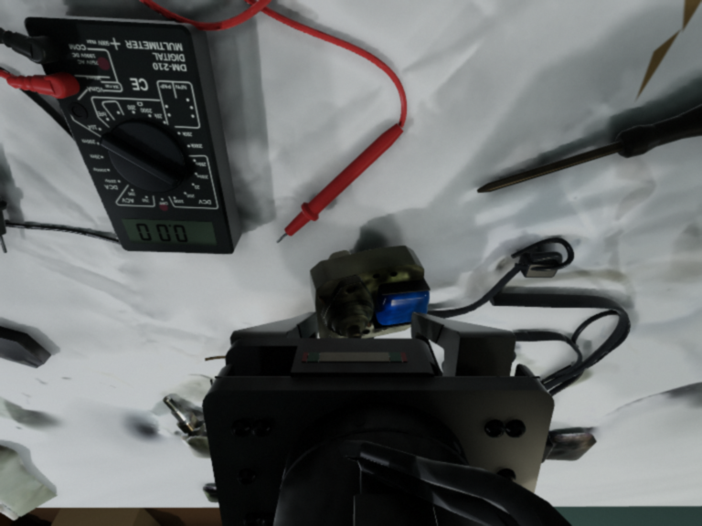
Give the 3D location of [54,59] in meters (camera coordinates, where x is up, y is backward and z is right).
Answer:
(0.088, -0.147, -0.128)

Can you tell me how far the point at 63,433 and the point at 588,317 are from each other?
1.875 ft

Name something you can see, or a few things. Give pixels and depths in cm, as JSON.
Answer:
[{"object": "black handled screwdriver", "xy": [632, 146], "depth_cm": 18.4}, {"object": "red test probe", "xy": [365, 156], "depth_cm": 19.4}, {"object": "black cable", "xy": [539, 265], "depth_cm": 23.5}, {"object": "black digital multimeter", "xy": [185, 198], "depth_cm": 19.3}]

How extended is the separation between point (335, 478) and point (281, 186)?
0.172m

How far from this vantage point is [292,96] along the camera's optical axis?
0.183 meters

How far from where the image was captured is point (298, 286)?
265 millimetres

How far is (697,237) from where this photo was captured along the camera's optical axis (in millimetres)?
239

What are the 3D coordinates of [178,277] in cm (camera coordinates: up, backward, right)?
(-1.1, -25.9, -13.0)

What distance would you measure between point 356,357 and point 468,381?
3.4 centimetres

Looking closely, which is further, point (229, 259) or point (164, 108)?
point (229, 259)

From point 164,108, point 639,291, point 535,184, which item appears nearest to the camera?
point 164,108

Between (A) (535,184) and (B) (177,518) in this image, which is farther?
(B) (177,518)

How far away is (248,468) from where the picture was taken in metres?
0.106

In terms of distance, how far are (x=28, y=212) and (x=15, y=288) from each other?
0.082 meters

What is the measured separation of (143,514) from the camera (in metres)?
1.303

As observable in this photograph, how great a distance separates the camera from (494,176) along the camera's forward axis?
0.692 ft

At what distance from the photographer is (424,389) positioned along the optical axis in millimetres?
97

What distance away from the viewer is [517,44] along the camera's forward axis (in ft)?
0.554
